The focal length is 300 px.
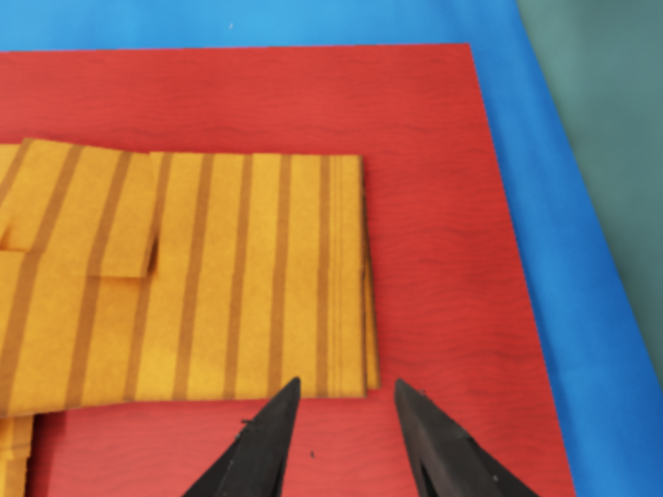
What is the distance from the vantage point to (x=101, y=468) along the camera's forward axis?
6.20 inches

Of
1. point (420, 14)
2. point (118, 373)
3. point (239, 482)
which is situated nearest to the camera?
point (239, 482)

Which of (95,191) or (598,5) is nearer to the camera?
(95,191)

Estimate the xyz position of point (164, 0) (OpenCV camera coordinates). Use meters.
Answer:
(-0.184, -0.275, 0.328)

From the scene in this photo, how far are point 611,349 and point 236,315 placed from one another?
31.4 centimetres

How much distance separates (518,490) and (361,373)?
105 millimetres

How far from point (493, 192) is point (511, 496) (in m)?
0.19

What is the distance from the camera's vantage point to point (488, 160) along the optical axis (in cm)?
21.2

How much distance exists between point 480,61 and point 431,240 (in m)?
0.26

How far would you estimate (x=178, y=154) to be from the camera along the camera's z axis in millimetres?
196

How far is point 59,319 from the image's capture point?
0.15 m

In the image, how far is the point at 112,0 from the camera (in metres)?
0.33

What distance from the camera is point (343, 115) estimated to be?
21.6 centimetres

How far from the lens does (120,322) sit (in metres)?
0.16

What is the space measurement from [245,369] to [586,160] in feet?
1.19

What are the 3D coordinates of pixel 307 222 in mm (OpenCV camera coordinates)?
(-15, -17, 186)

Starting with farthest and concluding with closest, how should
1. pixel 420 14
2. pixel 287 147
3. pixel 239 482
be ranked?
pixel 420 14 → pixel 287 147 → pixel 239 482

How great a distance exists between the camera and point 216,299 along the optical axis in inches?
6.77

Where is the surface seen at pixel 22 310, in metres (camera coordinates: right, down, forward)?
(-0.152, 0.030, 0.147)

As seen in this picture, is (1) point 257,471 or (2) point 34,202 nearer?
(1) point 257,471

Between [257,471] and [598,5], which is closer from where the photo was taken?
[257,471]

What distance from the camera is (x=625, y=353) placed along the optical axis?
0.838 ft

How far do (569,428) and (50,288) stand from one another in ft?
1.22
